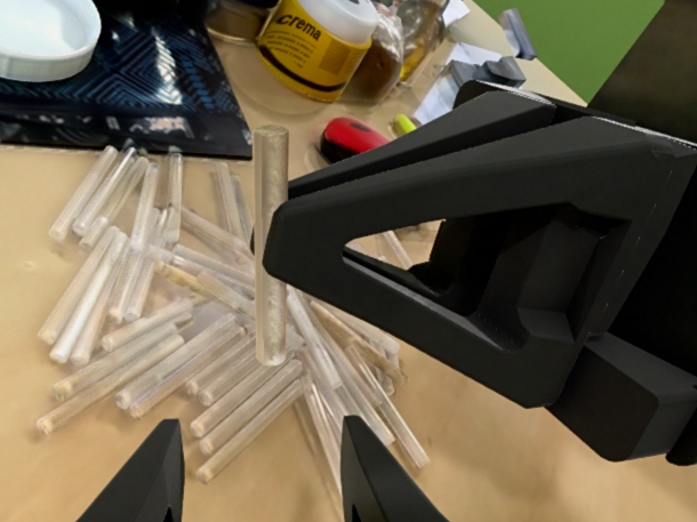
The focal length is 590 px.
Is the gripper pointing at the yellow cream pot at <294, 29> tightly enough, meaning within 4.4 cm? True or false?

true

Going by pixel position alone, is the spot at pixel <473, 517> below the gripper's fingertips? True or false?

true

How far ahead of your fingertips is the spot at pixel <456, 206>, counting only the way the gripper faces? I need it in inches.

1.2 in

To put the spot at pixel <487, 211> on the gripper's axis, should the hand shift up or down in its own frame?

up

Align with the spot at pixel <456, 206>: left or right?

right

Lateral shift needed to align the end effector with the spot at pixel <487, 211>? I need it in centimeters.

right: 4.6 cm

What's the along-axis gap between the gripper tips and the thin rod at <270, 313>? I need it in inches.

1.0 in

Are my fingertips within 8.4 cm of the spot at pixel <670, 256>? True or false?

false

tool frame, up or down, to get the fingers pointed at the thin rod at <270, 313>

up

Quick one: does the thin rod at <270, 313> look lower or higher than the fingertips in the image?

higher

